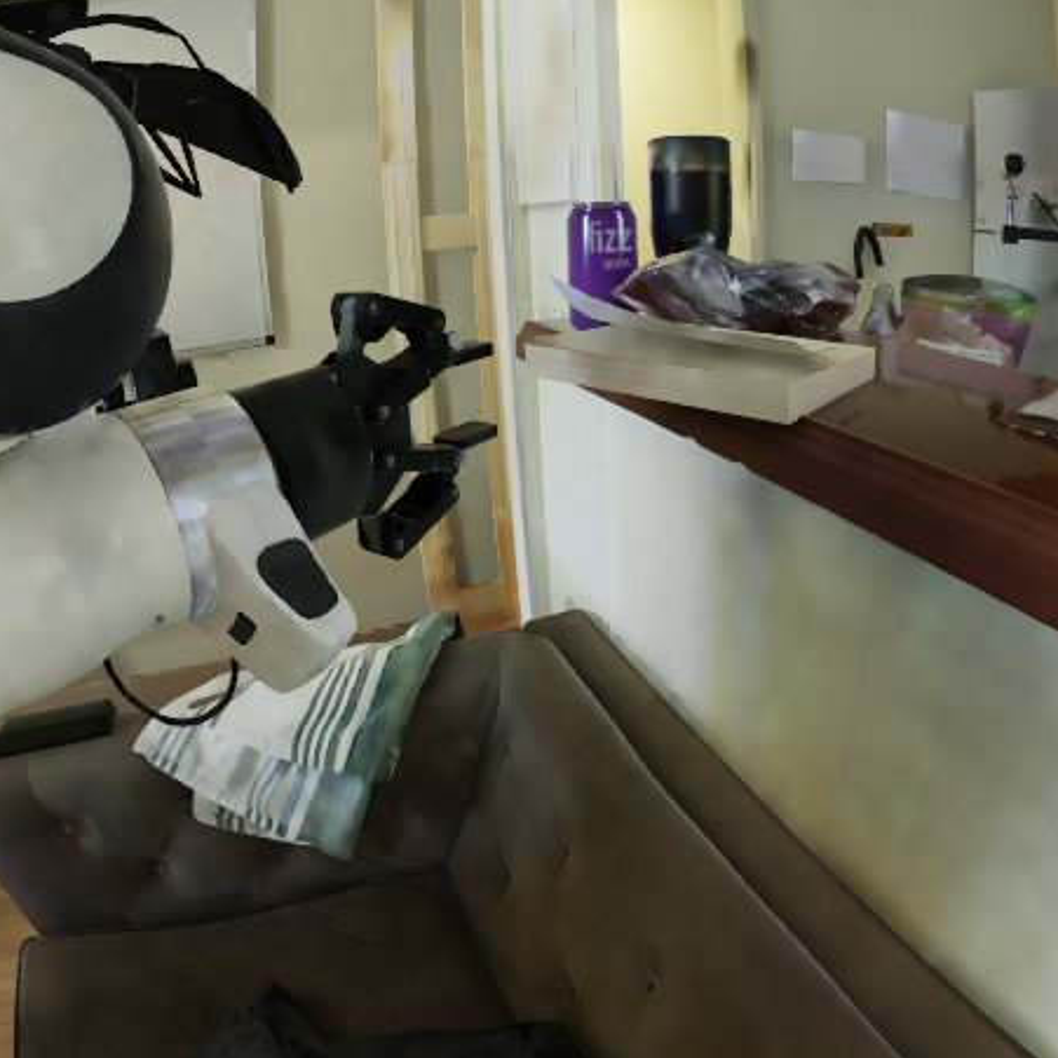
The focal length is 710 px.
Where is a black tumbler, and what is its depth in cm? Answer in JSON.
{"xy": [693, 167], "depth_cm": 64.4}
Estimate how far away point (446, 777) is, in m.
0.730
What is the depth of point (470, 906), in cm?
68.0
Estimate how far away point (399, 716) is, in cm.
66.3
